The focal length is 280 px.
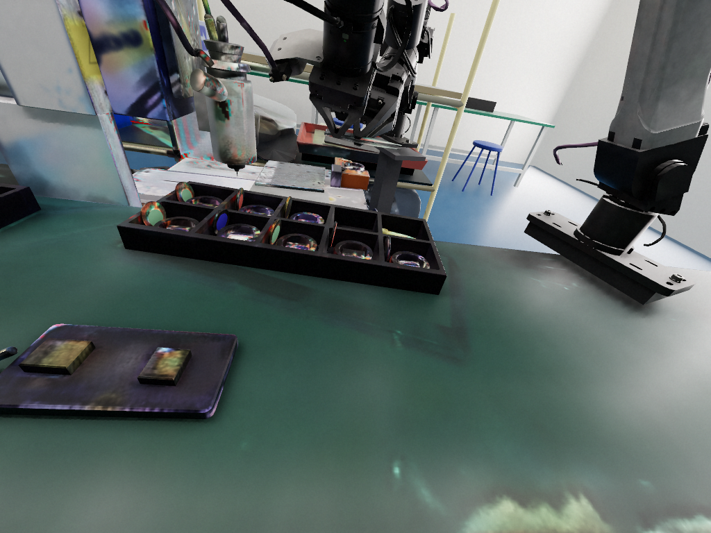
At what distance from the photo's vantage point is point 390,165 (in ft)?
2.87

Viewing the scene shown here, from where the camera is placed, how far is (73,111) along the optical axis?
0.31 m

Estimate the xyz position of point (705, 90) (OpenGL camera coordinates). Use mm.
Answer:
(341, 172, -276)

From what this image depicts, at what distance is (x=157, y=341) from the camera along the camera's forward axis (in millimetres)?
211

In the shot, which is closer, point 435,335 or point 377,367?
point 377,367

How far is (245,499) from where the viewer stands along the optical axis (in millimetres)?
153

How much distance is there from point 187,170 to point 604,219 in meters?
0.82

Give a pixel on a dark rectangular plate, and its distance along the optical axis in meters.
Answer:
[58, 384], 0.176 meters

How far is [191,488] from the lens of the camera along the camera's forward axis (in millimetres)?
153

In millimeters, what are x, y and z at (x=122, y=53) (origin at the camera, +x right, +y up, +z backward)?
(-252, 231, -305)

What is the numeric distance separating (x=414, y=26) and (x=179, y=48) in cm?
31.4

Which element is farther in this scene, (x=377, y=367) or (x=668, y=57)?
(x=668, y=57)

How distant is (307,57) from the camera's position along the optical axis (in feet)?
1.03

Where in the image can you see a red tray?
[304,146]

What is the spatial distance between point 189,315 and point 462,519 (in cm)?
24.5

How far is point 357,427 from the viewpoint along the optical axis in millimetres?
192

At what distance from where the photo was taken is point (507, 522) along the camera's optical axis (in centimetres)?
16.2

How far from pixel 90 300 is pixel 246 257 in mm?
133
